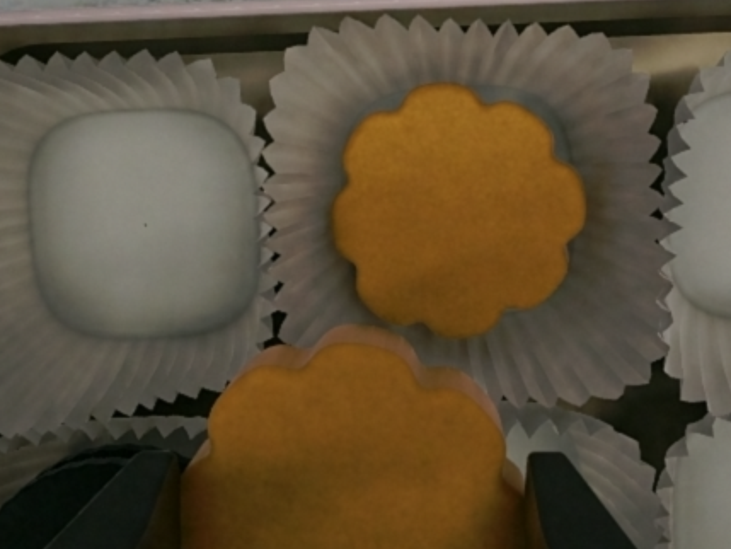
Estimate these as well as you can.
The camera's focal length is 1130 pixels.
Tell me if pixel x=484, y=461 is farther away than pixel x=172, y=350.
Answer:
No
what's the real distance pixel x=7, y=161 to the orange scalloped cookie near x=416, y=241
Write numbers in words.
Answer:
Seventy-two millimetres
Determine the additional camera distance of pixel x=496, y=372 over pixel x=319, y=461. Write numbers in words.
Answer:
Forty-eight millimetres
Estimate the distance from the camera to the orange scalloped cookie near x=416, y=241. Write numbers in words.
Answer:
One hundred eighty-four millimetres
